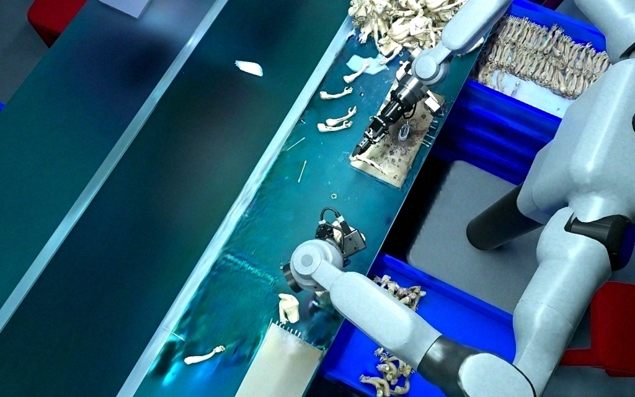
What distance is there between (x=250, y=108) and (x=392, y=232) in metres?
0.892

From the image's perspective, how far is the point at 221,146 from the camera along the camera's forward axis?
4.325ft

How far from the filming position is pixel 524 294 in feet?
2.324

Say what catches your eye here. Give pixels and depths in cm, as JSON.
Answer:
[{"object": "cream torso", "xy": [292, 312], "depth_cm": 114.5}]

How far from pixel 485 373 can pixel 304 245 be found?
352 millimetres

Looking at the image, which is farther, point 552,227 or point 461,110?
point 461,110

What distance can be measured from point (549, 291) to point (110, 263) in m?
1.100

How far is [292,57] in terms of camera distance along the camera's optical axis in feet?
4.563

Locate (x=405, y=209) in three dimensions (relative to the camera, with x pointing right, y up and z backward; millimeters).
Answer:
(394, -48, -1946)

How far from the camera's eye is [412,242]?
1.640m

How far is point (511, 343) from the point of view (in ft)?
4.225

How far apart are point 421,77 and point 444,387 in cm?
74.7

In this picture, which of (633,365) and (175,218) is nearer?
(175,218)

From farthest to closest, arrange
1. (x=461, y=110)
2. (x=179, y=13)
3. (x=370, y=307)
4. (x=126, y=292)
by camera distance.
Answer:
(x=461, y=110)
(x=179, y=13)
(x=126, y=292)
(x=370, y=307)

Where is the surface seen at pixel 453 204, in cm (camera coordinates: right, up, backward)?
(52.1, -2.3, -167.1)

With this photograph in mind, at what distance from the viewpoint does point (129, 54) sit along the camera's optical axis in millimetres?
1409

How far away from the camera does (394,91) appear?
3.665 ft

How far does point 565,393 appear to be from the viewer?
172.1 centimetres
